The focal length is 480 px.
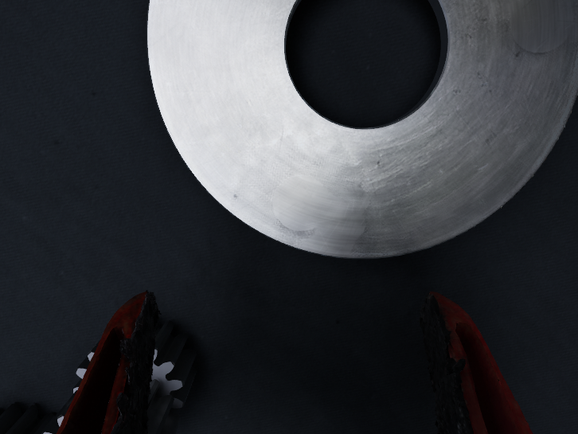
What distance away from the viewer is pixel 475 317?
0.200 meters

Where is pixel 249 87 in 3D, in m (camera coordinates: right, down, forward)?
(-0.012, -0.041, 0.150)

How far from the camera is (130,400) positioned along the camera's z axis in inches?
3.63

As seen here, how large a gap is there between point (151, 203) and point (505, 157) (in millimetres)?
131

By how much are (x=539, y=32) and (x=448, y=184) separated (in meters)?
0.053

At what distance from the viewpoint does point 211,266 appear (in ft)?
0.642

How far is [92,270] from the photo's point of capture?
19.6cm

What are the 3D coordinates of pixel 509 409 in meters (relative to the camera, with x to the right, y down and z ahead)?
(0.042, 0.037, 0.092)

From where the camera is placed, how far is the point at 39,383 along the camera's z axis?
0.674 feet

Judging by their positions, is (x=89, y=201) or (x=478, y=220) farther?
(x=89, y=201)

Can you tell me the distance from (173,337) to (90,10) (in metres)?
0.133

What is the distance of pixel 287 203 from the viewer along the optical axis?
0.156 meters

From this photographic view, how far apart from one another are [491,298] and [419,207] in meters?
0.069

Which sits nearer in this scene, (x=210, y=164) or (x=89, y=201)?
(x=210, y=164)

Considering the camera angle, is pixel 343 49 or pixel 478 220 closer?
pixel 478 220

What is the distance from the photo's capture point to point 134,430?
0.308 feet

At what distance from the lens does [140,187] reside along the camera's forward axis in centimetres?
19.0
